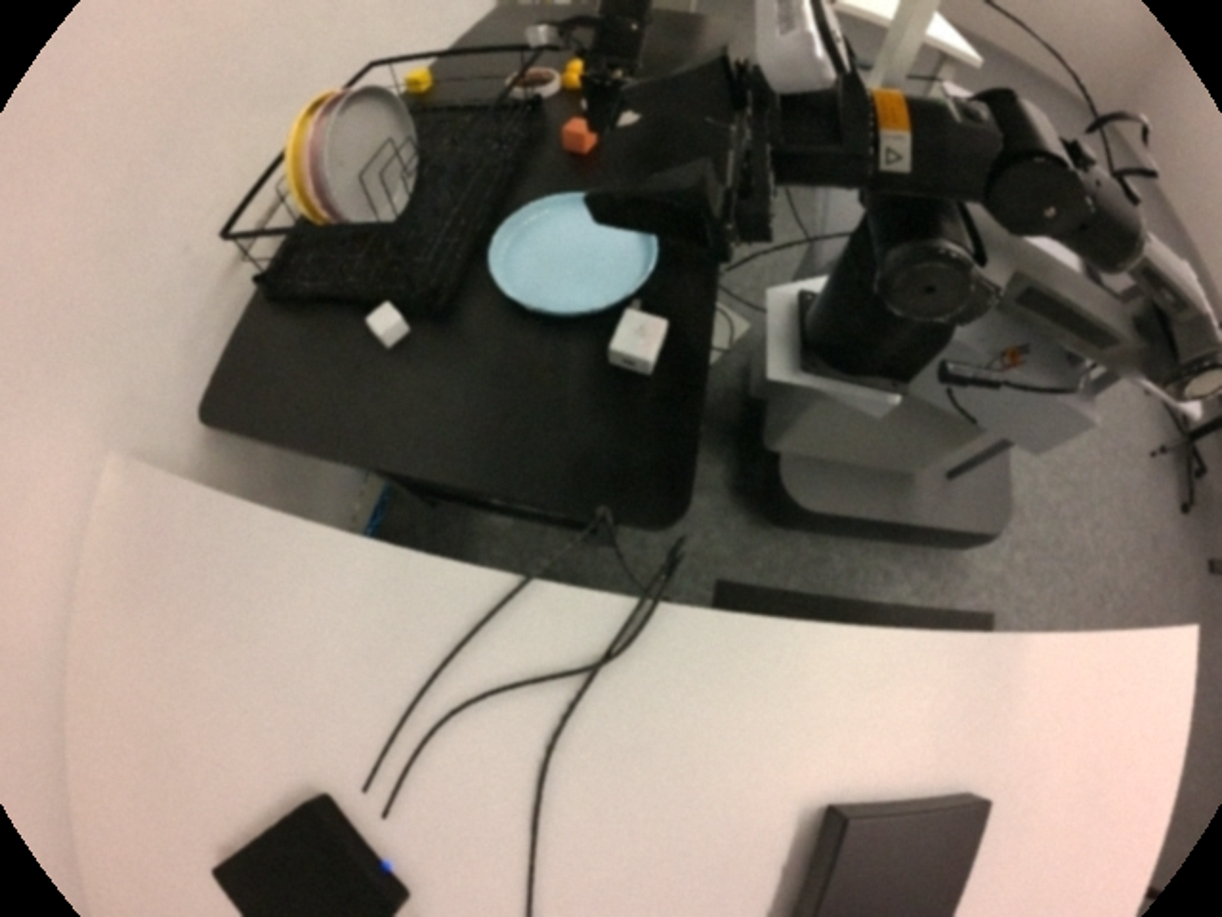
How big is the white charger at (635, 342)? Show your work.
True size ~ 5.7 cm
Opposite edges: (626, 368), (647, 314)
Size in the image = sqrt((647 - 626)**2 + (368 - 314)**2) = 58 px
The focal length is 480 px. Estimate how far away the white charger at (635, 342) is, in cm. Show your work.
Depth = focal length * true size / size in the image = 480 * 5.7 / 58 = 47.2 cm
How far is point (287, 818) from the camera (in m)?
0.222
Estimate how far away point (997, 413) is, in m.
0.529
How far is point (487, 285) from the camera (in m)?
0.497
